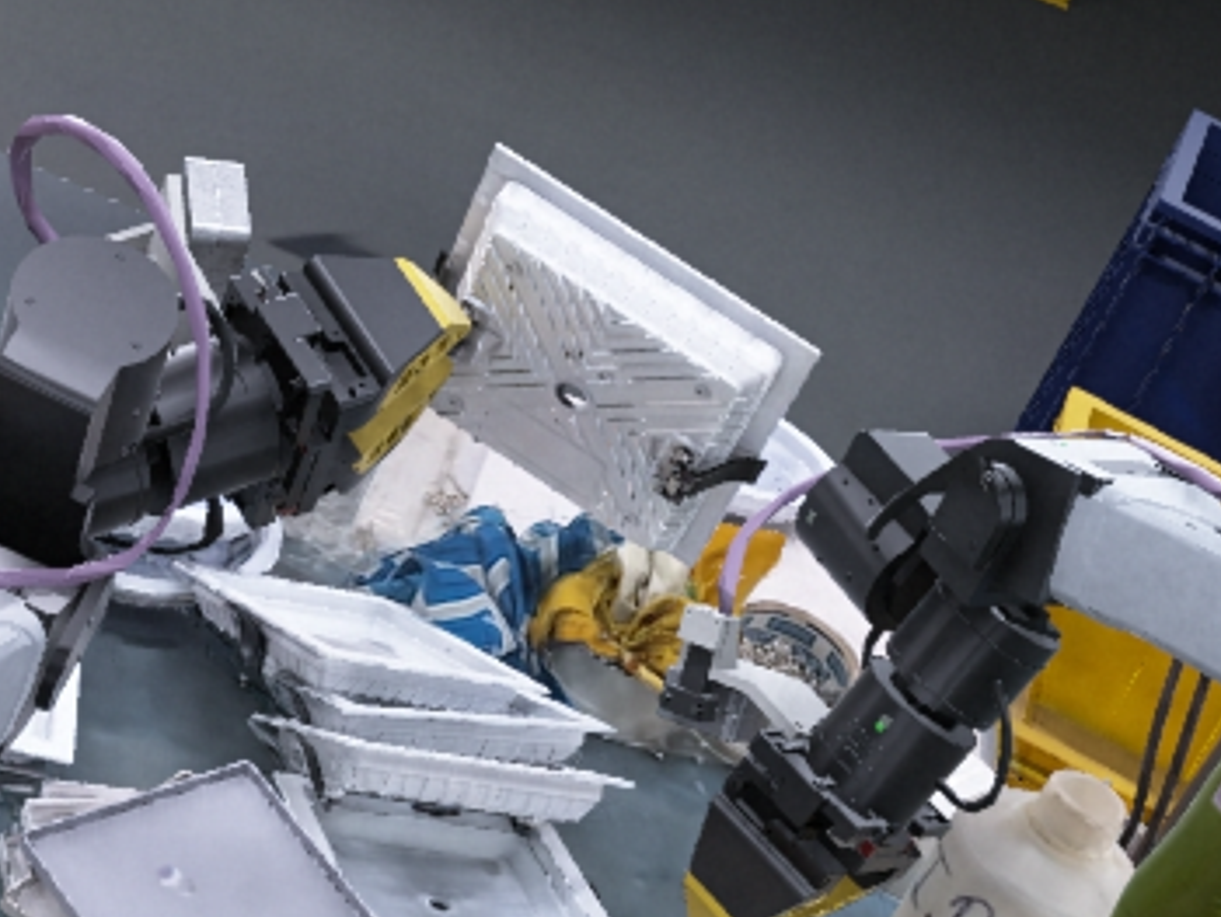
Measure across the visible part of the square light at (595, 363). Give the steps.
Real span ≈ 15.4 cm
Edge pixels: (436, 260), (761, 470)
Span in the image = sqrt((761 - 436)^2 + (470 - 260)^2) = 387 px
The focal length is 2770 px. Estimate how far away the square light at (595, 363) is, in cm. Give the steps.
Distance from the camera = focal length * real span / span in the image = 2770 * 15.4 / 387 = 110.2 cm
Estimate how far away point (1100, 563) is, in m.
1.08
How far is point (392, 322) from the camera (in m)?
1.03
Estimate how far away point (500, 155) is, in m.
1.05
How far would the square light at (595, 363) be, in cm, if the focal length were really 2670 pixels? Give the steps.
Distance from the camera = focal length * real span / span in the image = 2670 * 15.4 / 387 = 106.2 cm
